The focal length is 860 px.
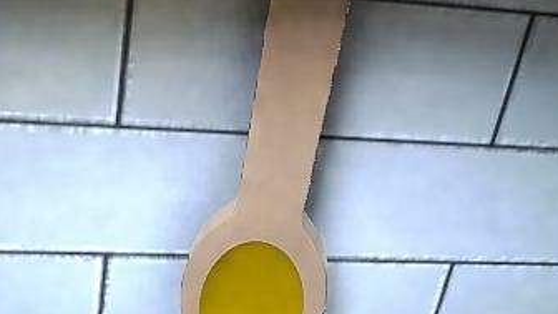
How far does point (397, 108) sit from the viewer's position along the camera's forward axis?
219mm

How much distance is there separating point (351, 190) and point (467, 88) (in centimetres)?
3.9

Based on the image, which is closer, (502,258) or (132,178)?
(132,178)

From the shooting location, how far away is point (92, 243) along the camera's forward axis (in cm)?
21.7

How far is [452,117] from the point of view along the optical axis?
8.81 inches

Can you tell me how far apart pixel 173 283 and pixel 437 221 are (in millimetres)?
75

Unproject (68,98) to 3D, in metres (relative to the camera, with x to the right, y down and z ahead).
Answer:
(-0.049, -0.014, 0.198)

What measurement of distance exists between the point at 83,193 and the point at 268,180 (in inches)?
1.92

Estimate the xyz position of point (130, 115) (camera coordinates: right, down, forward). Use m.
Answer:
(-0.036, -0.010, 0.203)

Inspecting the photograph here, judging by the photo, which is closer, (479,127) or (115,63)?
(115,63)

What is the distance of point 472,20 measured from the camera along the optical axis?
0.695 ft

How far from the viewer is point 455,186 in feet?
0.77

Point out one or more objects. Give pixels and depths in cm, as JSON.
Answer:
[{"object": "wooden spoon", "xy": [230, 268], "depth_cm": 20.7}]

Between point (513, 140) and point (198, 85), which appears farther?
point (513, 140)

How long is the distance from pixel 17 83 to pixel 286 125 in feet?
0.20

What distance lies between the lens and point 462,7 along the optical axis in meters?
0.21

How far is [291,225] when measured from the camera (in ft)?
0.65

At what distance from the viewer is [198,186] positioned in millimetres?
217
